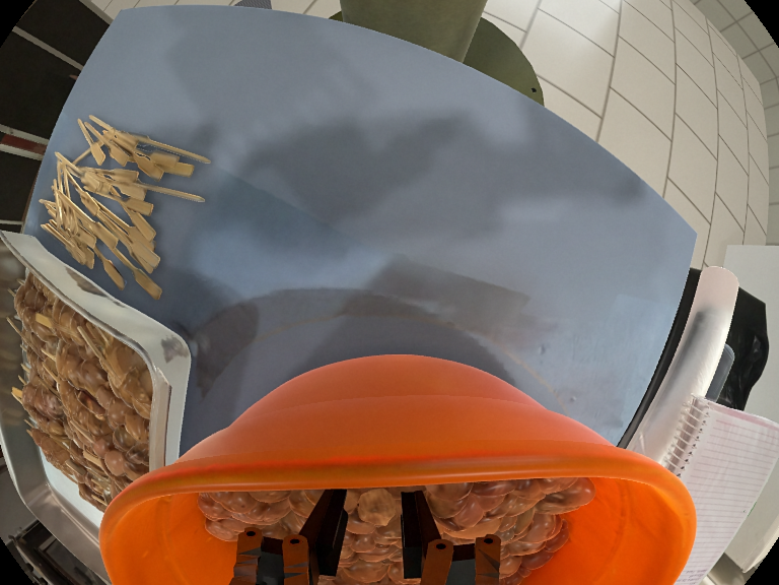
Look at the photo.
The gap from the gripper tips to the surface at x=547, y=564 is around 17 centimeters.
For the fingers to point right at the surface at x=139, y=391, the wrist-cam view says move up.
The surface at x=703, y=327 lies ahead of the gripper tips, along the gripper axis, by 3 centimeters.
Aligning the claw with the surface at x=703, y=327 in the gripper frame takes 31 centimeters to the right and 9 centimeters up.
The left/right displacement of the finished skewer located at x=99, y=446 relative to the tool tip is 25 centimeters to the left.
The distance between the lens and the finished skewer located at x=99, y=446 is 17 centimeters.
